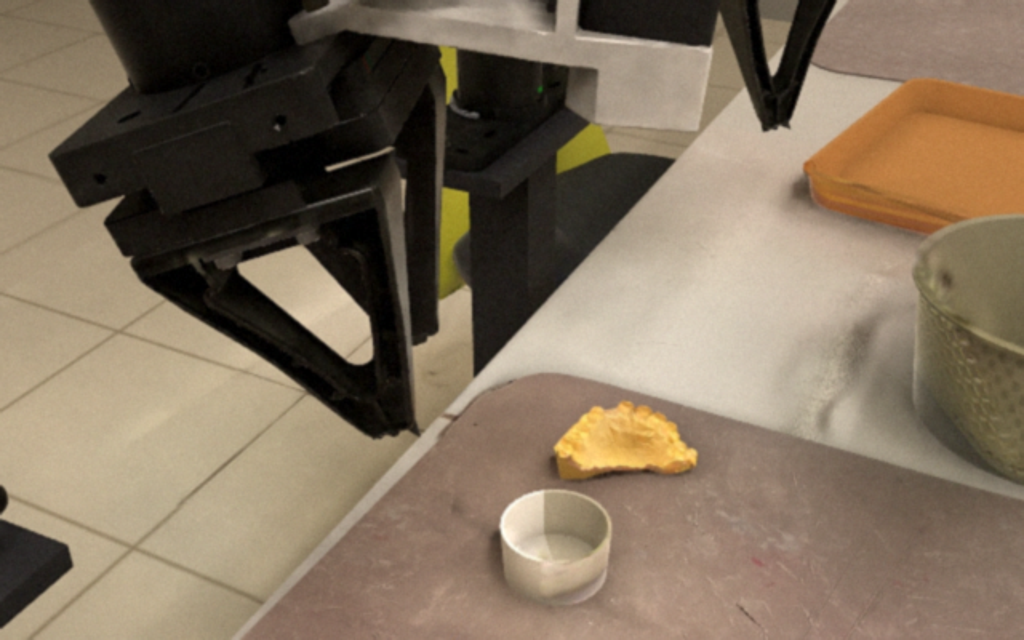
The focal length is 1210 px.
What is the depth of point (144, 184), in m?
0.253
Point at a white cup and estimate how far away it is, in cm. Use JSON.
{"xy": [554, 538], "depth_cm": 51.2}
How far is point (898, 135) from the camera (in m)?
0.891
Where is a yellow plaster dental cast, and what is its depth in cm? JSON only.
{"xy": [626, 437], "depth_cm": 56.1}
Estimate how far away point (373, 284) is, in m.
0.279
